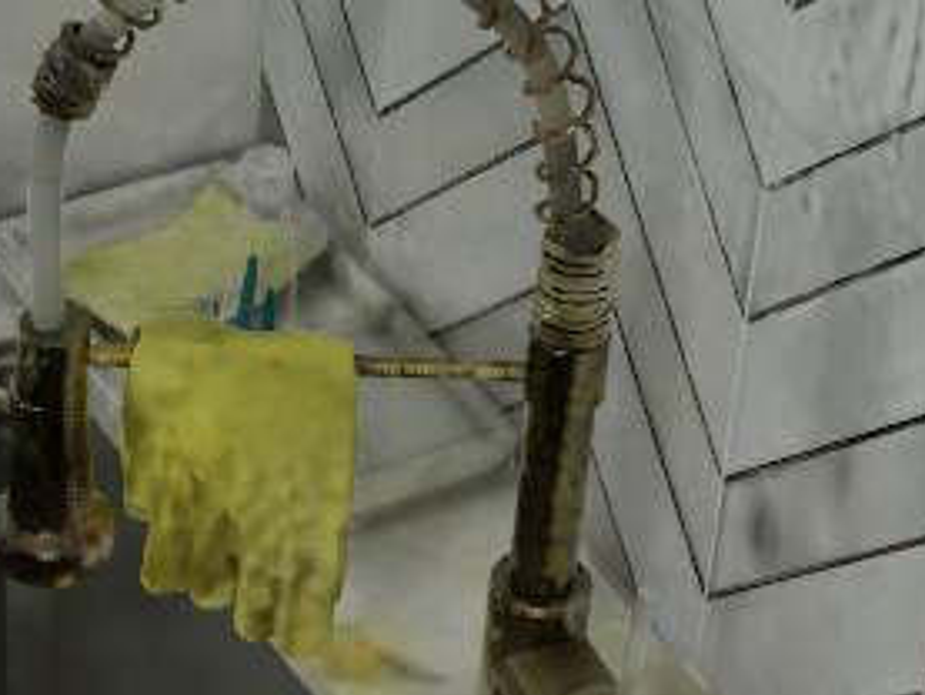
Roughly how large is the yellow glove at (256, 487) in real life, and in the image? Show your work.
Actual span ≈ 9.3 cm
Edges: (123, 475), (353, 496)
Span in pixels = √((353 - 123)² + (496 - 475)²) = 231 px
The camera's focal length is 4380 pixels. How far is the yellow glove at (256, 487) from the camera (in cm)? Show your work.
Distance from the camera = focal length · actual span / span in pixels = 4380 · 9.3 / 231 = 176.3 cm
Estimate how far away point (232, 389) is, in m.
1.727
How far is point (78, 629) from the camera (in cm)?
213.9
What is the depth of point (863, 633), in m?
1.774
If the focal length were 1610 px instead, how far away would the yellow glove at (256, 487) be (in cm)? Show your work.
Distance from the camera = focal length · actual span / span in pixels = 1610 · 9.3 / 231 = 64.8 cm
